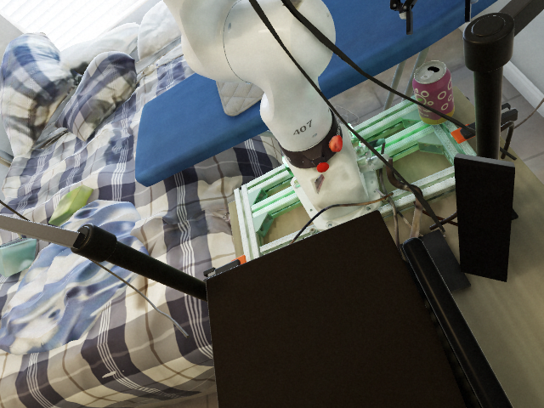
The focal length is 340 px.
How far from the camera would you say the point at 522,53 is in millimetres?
1385

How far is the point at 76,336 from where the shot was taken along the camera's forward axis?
105.7cm

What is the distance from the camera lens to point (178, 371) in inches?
39.02

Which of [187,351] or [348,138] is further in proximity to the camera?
[187,351]

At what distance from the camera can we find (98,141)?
1614mm

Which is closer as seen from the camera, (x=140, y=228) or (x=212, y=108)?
(x=212, y=108)

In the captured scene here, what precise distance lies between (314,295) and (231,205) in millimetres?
482

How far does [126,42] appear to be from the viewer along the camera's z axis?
1806 millimetres

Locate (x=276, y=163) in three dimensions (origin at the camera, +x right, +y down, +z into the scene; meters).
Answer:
(0.019, -0.162, 1.372)

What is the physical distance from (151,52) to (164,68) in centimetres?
17.7

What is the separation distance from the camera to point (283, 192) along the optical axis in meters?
0.789

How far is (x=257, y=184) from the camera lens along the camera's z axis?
0.854 meters

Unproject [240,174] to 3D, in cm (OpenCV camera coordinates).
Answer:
(-11.0, -10.1, 117.4)

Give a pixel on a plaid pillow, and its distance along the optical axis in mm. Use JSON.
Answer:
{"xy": [104, 73], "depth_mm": 1740}

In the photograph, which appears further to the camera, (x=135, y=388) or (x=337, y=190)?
(x=135, y=388)

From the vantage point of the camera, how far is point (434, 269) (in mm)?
416

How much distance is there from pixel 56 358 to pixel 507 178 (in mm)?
1247

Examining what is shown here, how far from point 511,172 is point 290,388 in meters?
0.374
